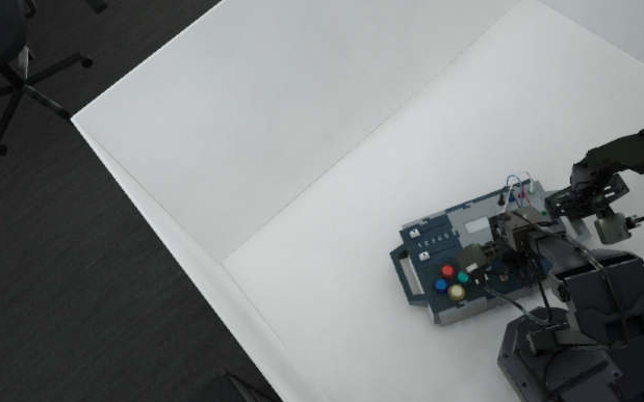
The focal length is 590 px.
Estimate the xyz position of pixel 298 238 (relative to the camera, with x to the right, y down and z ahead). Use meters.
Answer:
(-0.058, 0.090, 1.414)

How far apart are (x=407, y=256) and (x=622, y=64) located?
29.23 inches

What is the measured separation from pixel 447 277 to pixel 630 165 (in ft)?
1.342

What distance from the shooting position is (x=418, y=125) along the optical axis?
1.496 metres

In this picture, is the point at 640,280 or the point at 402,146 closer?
the point at 640,280

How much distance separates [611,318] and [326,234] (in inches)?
31.76

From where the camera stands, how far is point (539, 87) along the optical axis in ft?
4.837

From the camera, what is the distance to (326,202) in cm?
144.5

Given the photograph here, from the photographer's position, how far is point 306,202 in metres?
1.457

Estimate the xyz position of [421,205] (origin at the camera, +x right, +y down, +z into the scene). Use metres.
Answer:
(0.236, 0.010, 1.388)

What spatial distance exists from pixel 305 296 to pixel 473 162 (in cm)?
51.5

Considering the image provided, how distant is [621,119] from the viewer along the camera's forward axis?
4.548 feet

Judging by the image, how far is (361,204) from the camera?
1.422m

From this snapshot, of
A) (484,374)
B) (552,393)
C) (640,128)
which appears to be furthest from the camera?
(640,128)

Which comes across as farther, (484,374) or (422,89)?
(422,89)

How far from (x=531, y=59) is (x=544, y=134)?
234mm

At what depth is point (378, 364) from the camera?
1.236 m

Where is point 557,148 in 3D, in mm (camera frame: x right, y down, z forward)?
(555, -125, 1386)

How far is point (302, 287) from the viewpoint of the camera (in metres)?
1.352

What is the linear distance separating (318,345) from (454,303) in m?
0.310

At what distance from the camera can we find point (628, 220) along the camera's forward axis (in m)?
1.057

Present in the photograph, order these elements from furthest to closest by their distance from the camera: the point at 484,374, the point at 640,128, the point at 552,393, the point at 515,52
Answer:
1. the point at 515,52
2. the point at 640,128
3. the point at 484,374
4. the point at 552,393

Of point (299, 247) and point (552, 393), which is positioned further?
point (299, 247)
